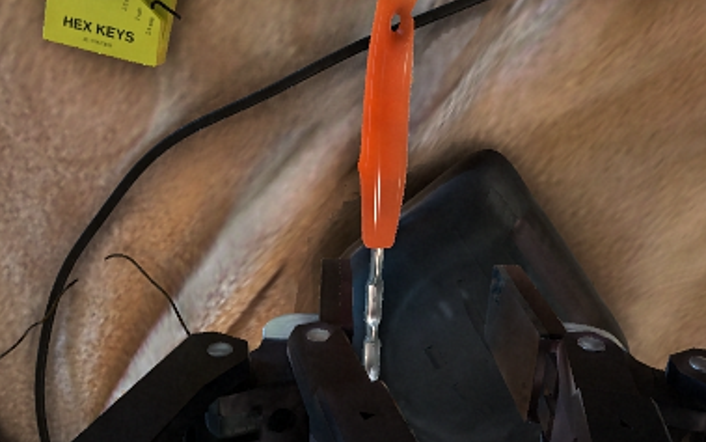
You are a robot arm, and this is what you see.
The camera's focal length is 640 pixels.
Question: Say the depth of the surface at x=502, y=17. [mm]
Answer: Approximately 257 mm.

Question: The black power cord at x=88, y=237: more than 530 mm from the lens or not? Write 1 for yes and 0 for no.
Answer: 0

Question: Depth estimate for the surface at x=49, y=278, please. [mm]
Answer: Looks like 298 mm.

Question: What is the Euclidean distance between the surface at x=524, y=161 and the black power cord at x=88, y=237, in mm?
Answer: Just about 200 mm.

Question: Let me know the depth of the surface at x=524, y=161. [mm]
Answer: About 288 mm.

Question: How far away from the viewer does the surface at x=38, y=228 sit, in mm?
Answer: I'd say 289 mm.

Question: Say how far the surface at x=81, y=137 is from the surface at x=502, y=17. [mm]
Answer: I'd say 187 mm.

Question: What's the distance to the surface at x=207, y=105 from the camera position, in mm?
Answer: Its depth is about 273 mm.

